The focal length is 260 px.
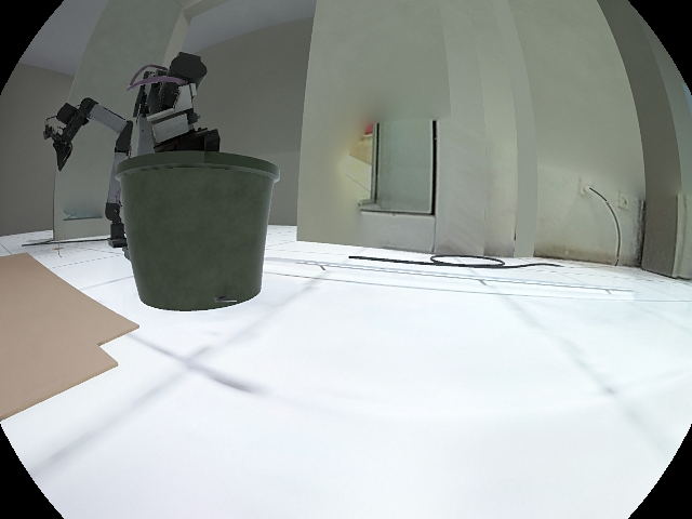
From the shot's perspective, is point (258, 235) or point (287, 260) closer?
point (258, 235)

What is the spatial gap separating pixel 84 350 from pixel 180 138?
10.72 inches

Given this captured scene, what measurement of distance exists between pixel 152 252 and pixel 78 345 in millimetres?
129

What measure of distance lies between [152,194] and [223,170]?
8.2 cm

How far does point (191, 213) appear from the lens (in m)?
0.237

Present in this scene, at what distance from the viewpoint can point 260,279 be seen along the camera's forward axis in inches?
13.21

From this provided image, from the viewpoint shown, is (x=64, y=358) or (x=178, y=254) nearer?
(x=64, y=358)

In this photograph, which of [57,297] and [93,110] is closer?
[57,297]

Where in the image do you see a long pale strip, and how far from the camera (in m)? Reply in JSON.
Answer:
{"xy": [351, 269], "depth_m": 0.492}

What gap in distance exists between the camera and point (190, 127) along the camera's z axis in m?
0.274

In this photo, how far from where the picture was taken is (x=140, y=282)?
244 mm

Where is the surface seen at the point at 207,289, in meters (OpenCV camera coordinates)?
(-0.150, 0.032, 0.257)

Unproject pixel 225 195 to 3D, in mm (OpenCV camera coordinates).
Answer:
(-129, -69, 257)

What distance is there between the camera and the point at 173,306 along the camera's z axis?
243 millimetres

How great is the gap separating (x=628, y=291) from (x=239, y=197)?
29.19 inches

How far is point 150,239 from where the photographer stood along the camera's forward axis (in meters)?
0.228

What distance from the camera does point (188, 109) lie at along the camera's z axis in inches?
9.22

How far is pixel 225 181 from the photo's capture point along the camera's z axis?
25.4 centimetres

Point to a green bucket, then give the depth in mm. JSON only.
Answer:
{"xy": [187, 240], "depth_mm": 239}
